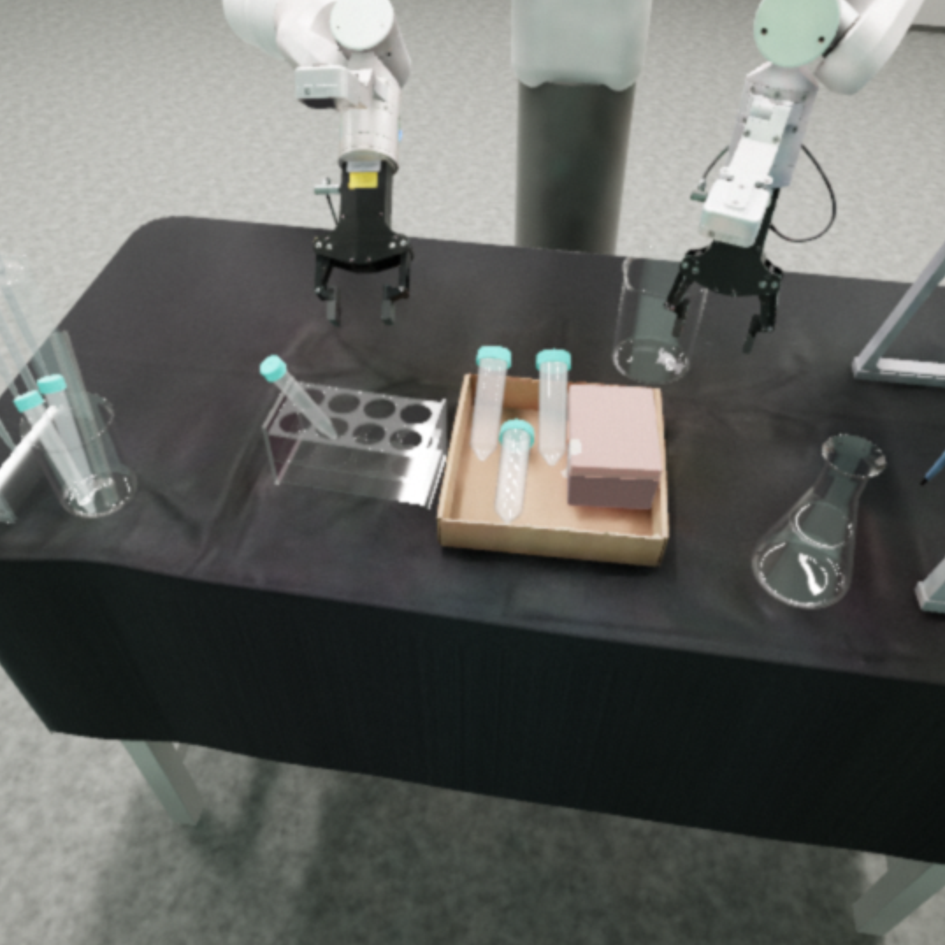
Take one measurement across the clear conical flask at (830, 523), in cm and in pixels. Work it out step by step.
Actual span ≈ 15.3 cm
Edges: (779, 600), (881, 449)
Span in pixels = √((881 - 779)² + (600 - 449)²) = 182 px
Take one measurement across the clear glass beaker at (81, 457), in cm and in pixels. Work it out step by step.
Actual span ≈ 7.2 cm
Edges: (45, 476), (121, 437)
Span in pixels = √((121 - 45)² + (476 - 437)²) = 85 px
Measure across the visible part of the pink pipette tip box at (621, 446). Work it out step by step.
Actual span ≈ 8.4 cm
Edges: (567, 444), (658, 449)
Span in pixels = √((658 - 567)² + (449 - 444)²) = 91 px
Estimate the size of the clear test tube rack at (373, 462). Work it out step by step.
Actual span ≈ 17.1 cm
Edges: (263, 433), (446, 455)
Span in pixels = √((446 - 263)² + (455 - 433)²) = 184 px
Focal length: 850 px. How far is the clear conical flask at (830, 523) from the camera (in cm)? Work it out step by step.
Distance from the camera = focal length × actual span / span in pixels = 850 × 15.3 / 182 = 71.5 cm
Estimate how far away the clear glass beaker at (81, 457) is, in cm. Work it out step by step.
Distance from the camera = focal length × actual span / span in pixels = 850 × 7.2 / 85 = 72.0 cm
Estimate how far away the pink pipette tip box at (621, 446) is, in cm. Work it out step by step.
Distance from the camera = focal length × actual span / span in pixels = 850 × 8.4 / 91 = 78.5 cm
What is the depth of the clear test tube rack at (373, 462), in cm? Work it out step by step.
Distance from the camera = focal length × actual span / span in pixels = 850 × 17.1 / 184 = 79.0 cm
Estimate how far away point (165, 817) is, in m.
1.36
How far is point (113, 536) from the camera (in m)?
0.78
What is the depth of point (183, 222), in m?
1.15
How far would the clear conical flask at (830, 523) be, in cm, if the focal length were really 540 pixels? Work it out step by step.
Distance from the camera = focal length × actual span / span in pixels = 540 × 15.3 / 182 = 45.4 cm
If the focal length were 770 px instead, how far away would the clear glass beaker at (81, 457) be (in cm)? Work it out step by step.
Distance from the camera = focal length × actual span / span in pixels = 770 × 7.2 / 85 = 65.2 cm
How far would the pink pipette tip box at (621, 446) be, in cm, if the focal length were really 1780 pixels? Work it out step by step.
Distance from the camera = focal length × actual span / span in pixels = 1780 × 8.4 / 91 = 164.3 cm
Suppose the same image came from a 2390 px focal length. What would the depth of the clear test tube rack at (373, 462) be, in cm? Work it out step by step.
Distance from the camera = focal length × actual span / span in pixels = 2390 × 17.1 / 184 = 222.1 cm
